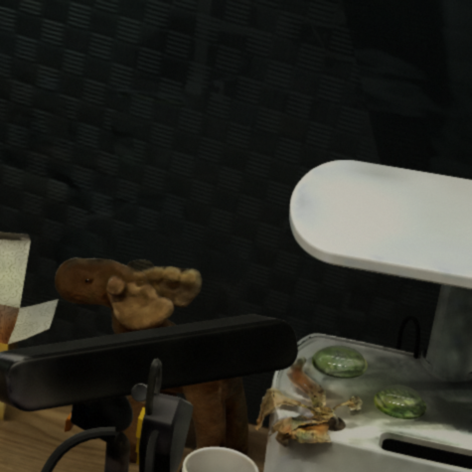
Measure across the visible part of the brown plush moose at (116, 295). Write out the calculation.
Physical size: about 11.8 cm
Edge pixels: (59, 294), (193, 298)
Size in pixels = sqrt((193 - 59)^2 + (298 - 294)^2) = 134 px
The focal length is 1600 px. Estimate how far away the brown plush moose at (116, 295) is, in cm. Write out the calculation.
Depth = focal length * physical size / size in pixels = 1600 * 11.8 / 134 = 140.9 cm
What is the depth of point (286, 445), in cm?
119.7
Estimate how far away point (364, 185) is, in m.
1.198
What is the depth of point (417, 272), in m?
1.101
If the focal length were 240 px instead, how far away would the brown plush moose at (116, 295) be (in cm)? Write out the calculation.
Depth = focal length * physical size / size in pixels = 240 * 11.8 / 134 = 21.1 cm
